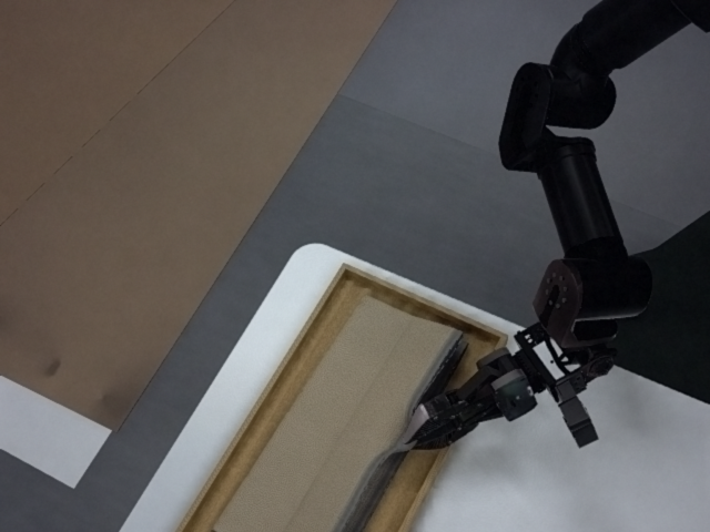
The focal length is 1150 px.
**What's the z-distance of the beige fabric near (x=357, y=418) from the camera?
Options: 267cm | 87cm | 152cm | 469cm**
152cm

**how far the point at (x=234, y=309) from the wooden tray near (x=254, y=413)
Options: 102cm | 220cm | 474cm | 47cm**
102cm

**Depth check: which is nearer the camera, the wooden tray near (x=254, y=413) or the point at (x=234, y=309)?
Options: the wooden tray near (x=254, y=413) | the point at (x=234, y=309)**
the wooden tray near (x=254, y=413)

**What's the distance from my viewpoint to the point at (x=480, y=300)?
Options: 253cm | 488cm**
253cm

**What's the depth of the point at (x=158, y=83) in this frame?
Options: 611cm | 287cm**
287cm

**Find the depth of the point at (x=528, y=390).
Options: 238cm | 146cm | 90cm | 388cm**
146cm

